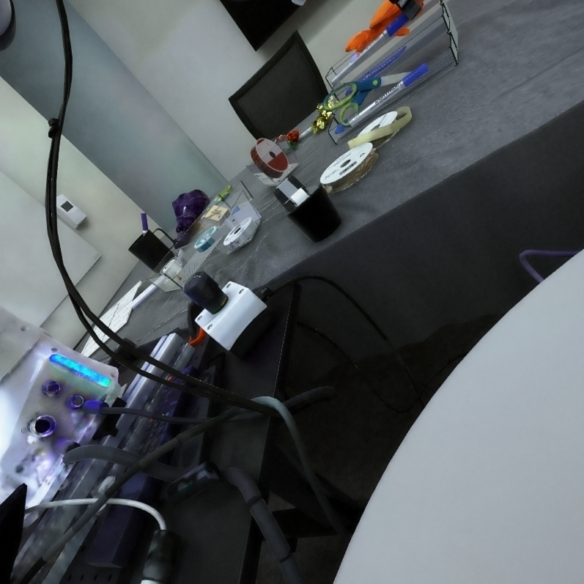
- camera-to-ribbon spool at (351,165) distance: 24 inches
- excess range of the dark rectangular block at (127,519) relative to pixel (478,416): 3 inches
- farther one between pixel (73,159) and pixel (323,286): pixel (73,159)
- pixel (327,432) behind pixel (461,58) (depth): 22 inches
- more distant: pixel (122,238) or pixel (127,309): pixel (122,238)
